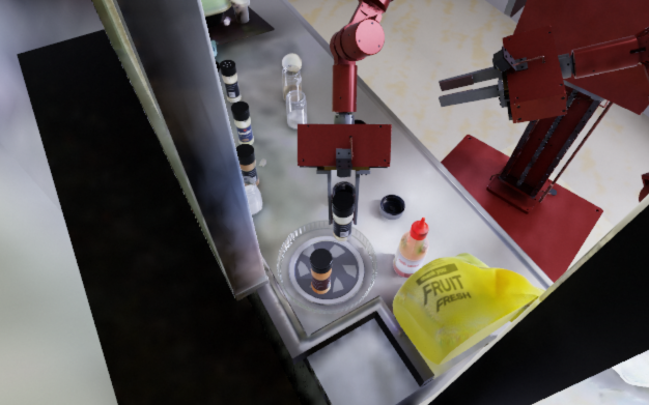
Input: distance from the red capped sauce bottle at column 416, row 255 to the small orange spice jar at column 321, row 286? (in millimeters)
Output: 186 millimeters.
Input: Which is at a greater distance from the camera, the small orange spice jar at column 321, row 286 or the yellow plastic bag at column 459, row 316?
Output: The small orange spice jar.
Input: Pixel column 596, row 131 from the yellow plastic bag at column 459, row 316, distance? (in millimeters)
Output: 1984 millimeters.
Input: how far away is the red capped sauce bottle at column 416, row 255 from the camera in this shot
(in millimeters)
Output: 811 millimeters.
